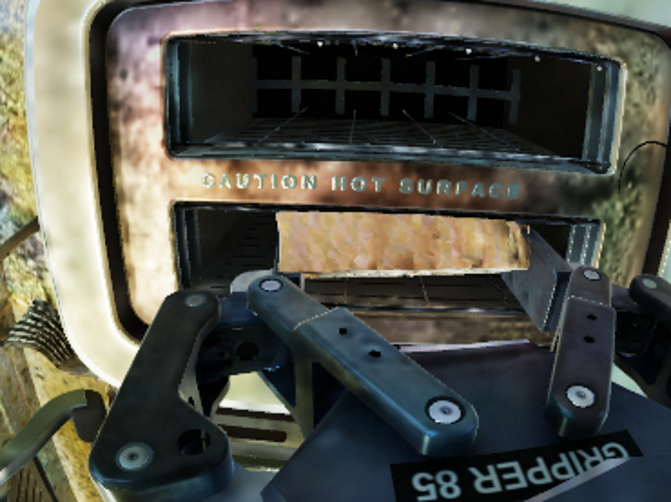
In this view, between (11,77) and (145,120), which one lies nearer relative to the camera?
(145,120)

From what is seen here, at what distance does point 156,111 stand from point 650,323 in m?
0.160

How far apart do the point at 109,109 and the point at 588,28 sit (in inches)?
6.09

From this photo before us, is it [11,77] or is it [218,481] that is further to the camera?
[11,77]

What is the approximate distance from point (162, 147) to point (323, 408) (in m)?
0.096

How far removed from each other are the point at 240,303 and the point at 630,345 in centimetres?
10.9

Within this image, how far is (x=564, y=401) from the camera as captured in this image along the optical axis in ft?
0.238

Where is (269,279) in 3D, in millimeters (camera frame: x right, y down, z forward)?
(-16, 7, 117)

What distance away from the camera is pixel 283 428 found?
35.8 cm

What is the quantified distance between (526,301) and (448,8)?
0.308ft

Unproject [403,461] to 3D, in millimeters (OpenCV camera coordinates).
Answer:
(11, 33, 71)

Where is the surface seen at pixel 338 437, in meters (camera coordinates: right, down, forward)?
(0.000, 0.031, 0.076)

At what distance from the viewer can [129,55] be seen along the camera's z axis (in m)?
0.134

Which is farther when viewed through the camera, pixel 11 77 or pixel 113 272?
pixel 11 77

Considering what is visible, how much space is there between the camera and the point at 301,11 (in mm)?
127

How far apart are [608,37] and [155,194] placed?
155 mm

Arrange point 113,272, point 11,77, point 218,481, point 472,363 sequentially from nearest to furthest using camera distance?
point 218,481 < point 472,363 < point 113,272 < point 11,77

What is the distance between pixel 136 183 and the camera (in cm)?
14.9

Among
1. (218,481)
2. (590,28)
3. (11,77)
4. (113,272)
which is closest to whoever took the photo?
(218,481)

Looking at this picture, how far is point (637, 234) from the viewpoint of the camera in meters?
0.146

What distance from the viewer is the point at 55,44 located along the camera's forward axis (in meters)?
0.122

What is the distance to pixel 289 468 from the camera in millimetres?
70

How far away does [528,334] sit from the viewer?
0.532 feet
